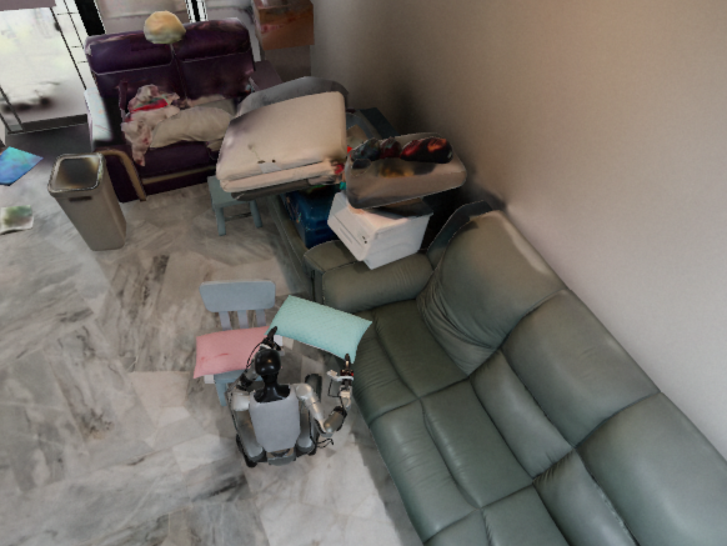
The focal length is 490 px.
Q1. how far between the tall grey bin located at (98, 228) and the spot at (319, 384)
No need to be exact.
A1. Just about 1.9 meters.

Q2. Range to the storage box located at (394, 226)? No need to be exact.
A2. 2.4 meters or so.

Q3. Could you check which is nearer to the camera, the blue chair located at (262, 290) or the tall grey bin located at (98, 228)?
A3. The blue chair is closest.

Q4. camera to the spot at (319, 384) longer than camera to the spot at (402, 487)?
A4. Yes.

